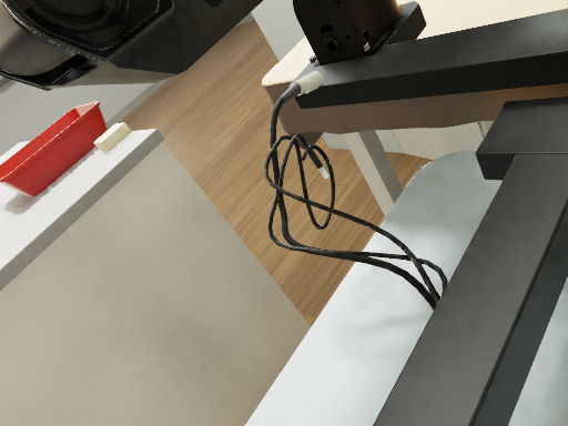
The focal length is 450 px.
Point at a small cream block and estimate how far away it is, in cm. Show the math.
Pixel: (118, 133)
Opposite edges: (99, 148), (126, 125)
Size in the image = sqrt((126 - 99)**2 + (148 - 125)**2) = 35 px
Physical size ~ 7.1 cm
Distance from the camera = focal length * physical size / size in the image = 450 * 7.1 / 35 = 91.3 cm
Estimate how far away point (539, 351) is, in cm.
29.9
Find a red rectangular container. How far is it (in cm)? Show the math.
Pixel: (64, 142)
Opposite edges: (9, 187), (101, 114)
Size in the image = sqrt((101 - 9)**2 + (187 - 114)**2) = 117 px
Physical size ~ 23.8 cm
Distance from the camera = focal length * physical size / size in the image = 450 * 23.8 / 117 = 91.5 cm
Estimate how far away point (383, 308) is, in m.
0.390
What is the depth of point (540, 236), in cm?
23.1
